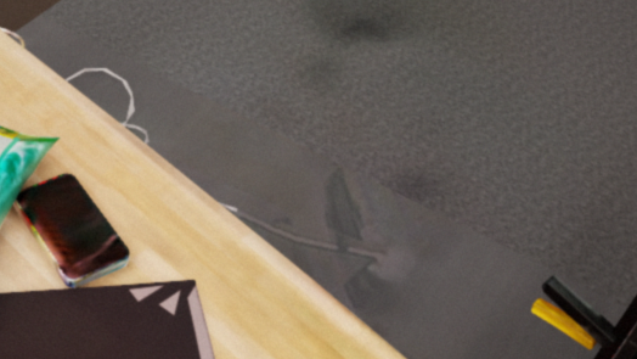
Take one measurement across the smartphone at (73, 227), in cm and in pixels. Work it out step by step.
Real size ≈ 7.5 cm
Opposite edges: (41, 249), (100, 210)
Size in pixels = sqrt((100 - 41)^2 + (249 - 210)^2) = 71 px
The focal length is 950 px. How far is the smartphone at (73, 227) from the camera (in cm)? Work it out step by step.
Distance from the camera = focal length * real size / size in pixels = 950 * 7.5 / 71 = 100.4 cm
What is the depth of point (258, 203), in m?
2.341
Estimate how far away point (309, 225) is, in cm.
229.9
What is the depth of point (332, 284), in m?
2.174
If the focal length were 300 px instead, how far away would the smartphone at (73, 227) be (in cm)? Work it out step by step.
Distance from the camera = focal length * real size / size in pixels = 300 * 7.5 / 71 = 31.7 cm
